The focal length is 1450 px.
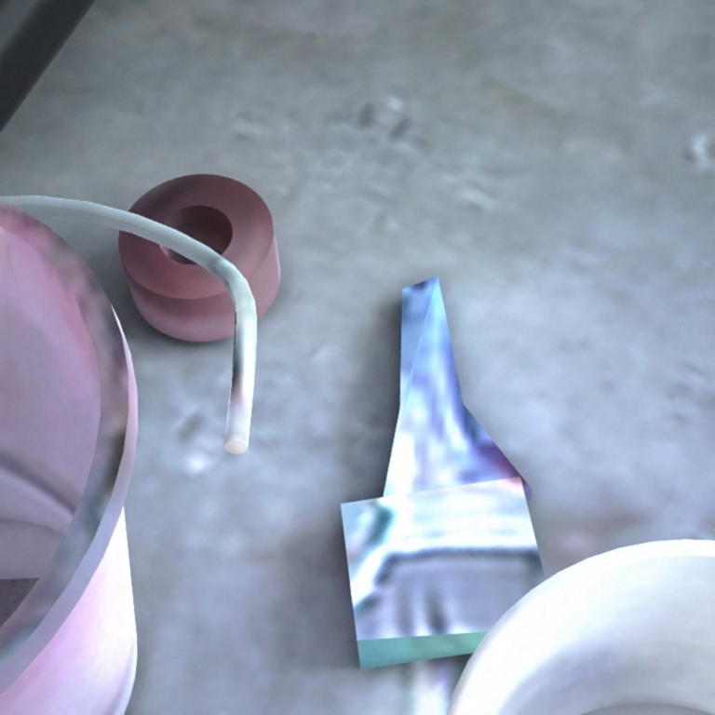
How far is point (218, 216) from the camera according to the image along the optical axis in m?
0.794

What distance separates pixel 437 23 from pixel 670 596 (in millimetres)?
485

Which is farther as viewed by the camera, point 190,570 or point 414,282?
point 414,282

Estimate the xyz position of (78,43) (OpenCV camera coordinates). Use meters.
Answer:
(-0.178, -0.201, 0.924)

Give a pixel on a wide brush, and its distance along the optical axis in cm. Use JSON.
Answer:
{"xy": [457, 568], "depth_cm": 68.7}

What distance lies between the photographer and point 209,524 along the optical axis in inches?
29.01

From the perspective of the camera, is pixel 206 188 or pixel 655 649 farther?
pixel 206 188

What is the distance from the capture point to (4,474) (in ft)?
2.340

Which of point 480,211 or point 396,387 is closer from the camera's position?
point 396,387

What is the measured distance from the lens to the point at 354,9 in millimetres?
928

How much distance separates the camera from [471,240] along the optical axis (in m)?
0.825

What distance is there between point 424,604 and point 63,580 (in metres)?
0.230

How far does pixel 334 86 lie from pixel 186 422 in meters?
0.249

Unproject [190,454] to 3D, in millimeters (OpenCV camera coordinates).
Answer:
(-88, 51, 759)

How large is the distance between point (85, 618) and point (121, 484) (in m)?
0.069

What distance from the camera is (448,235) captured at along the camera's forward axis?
0.828 m

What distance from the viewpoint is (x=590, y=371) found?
775 mm

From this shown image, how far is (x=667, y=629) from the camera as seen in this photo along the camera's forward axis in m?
0.567
